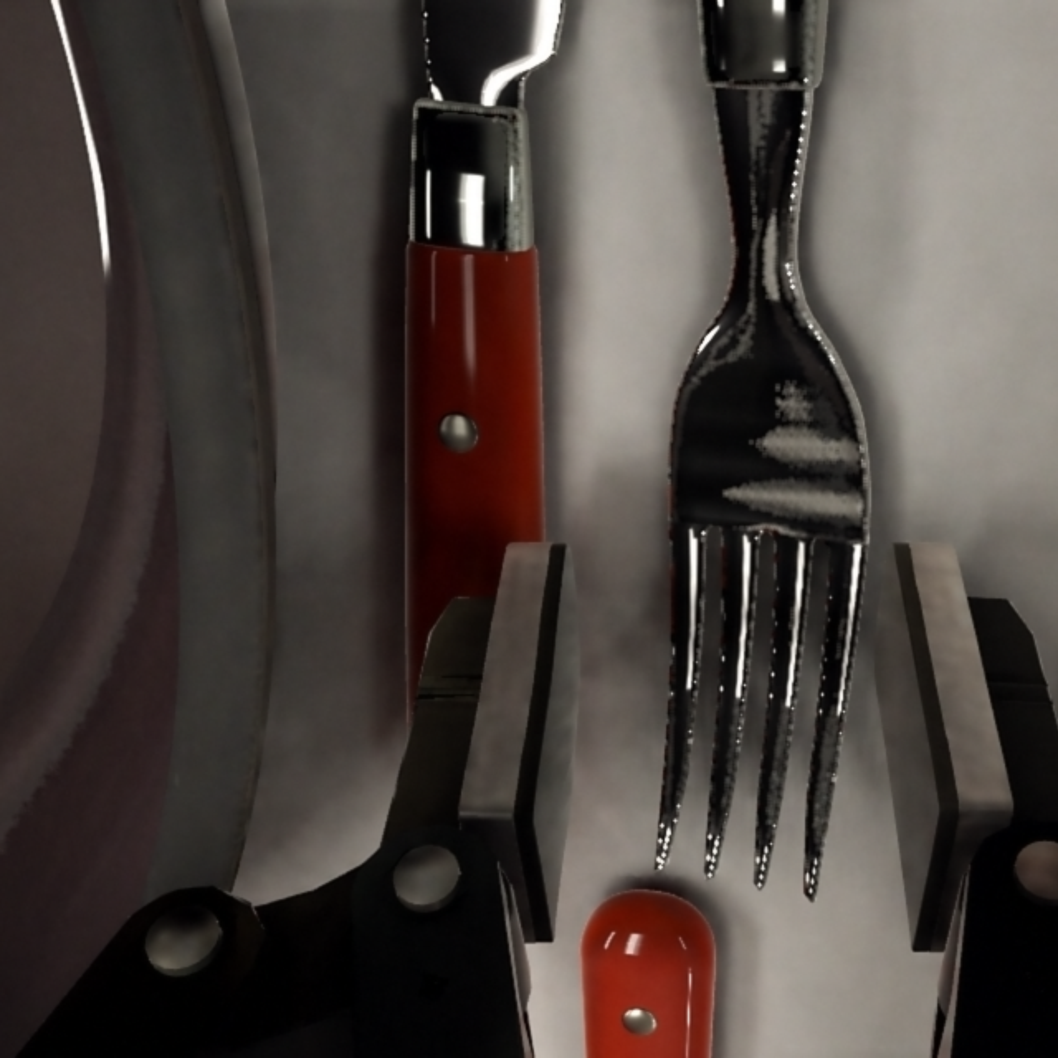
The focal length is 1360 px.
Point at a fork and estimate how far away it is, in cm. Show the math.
Pixel: (762, 424)
Edges: (668, 446), (867, 452)
Span in the image = √((867 − 668)² + (452 − 446)²) = 199 px
Real span ≈ 2.3 cm
Depth = focal length × real span / span in the image = 1360 × 2.3 / 199 = 15.7 cm
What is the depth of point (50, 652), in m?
0.186
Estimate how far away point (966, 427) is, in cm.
15.2
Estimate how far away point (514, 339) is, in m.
0.149
